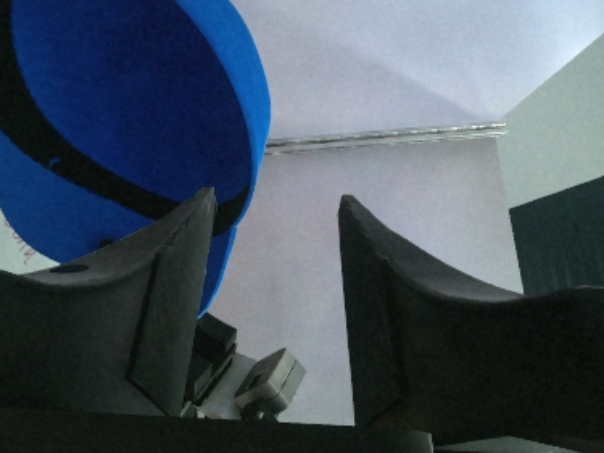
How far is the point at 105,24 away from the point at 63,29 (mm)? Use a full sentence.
The direct distance between the point at 105,24 and the point at 63,29 works out to 26 millimeters.
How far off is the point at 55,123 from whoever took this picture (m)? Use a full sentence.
From the viewpoint of this photo, the point at 55,123 is 0.274 meters away.
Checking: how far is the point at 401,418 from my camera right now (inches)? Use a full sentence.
The distance between the lens and the point at 401,418 is 3.3 inches.
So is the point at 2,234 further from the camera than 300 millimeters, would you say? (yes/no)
Yes
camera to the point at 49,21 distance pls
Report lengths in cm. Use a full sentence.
The range from the camera to the point at 49,21 is 24.2 centimeters.
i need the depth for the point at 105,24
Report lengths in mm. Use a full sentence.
Looking through the camera, the point at 105,24 is about 263 millimeters away.
